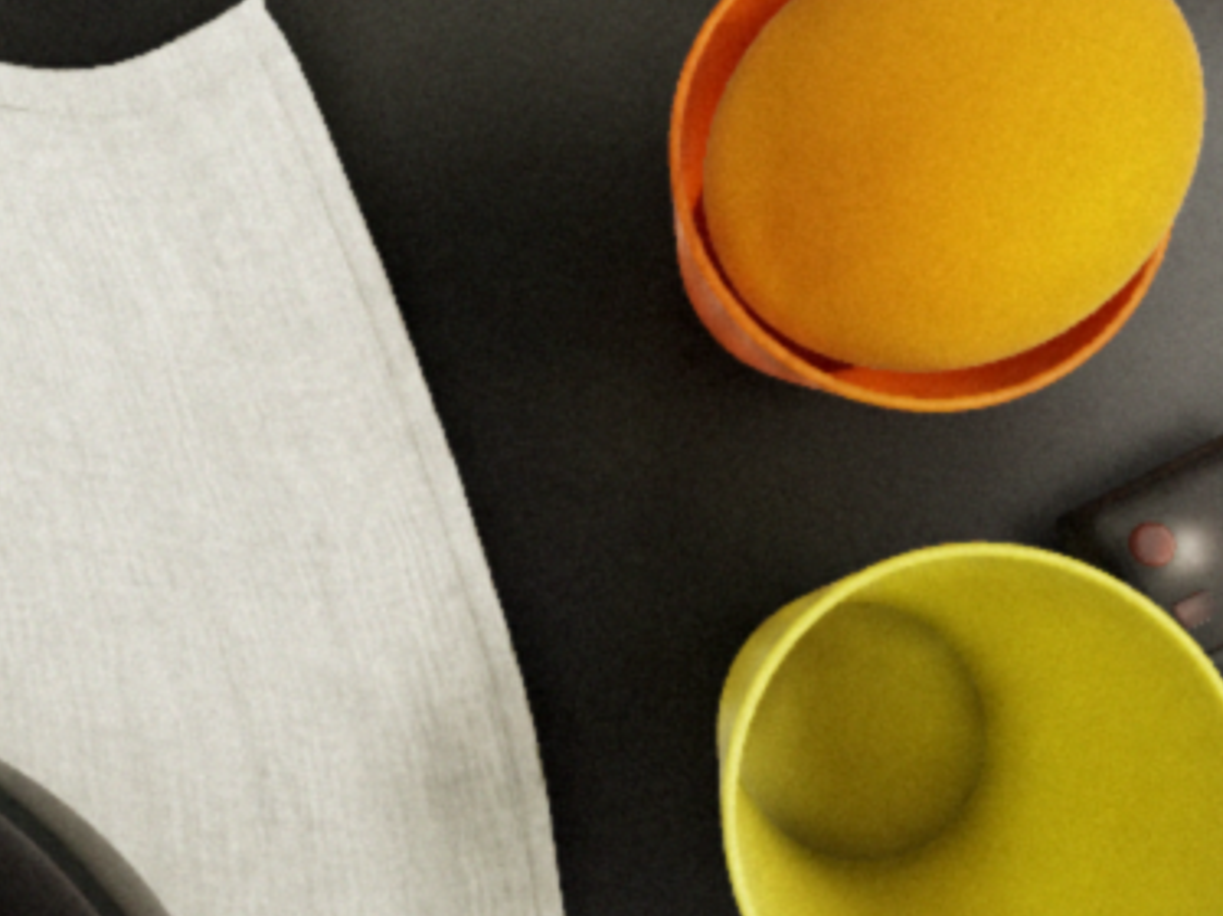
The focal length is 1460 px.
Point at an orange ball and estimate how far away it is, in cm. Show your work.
Location: (1015, 109)
Edges: (736, 290), (1171, 0)
Size in the image = √((1171 − 736)² + (290 − 0)²) = 523 px
Physical size ≈ 6.9 cm
Depth = focal length × physical size ÷ size in the image = 1460 × 6.9 ÷ 523 = 19.3 cm
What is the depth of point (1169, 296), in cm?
30.3
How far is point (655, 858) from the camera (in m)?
0.289
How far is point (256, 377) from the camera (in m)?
0.298
